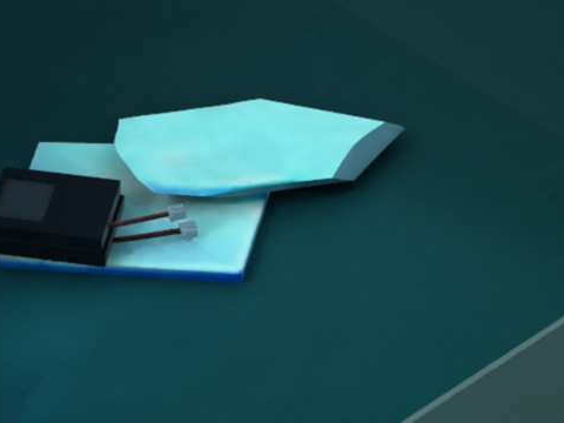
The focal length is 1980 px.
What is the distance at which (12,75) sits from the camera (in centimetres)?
56.4

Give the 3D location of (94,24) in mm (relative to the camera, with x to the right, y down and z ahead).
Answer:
(-56, -56, 587)

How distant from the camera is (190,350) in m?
0.476

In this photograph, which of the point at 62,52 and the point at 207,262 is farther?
the point at 62,52

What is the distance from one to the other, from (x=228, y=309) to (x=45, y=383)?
0.051 m

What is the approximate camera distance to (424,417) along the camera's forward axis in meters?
0.464

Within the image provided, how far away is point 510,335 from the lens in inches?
19.15

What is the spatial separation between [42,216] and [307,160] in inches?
2.85

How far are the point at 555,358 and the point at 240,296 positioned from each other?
8.1 centimetres

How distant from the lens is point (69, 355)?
0.473 m

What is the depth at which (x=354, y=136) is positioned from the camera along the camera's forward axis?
1.736 feet

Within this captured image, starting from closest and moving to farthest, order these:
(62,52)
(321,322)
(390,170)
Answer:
(321,322) < (390,170) < (62,52)

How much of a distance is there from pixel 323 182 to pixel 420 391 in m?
0.076

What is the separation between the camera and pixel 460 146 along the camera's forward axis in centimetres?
54.8

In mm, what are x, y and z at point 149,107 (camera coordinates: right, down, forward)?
(-37, -29, 555)

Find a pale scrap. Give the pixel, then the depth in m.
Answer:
[268,136], 0.519 m

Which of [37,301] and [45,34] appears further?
[45,34]

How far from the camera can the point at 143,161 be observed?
0.513 m
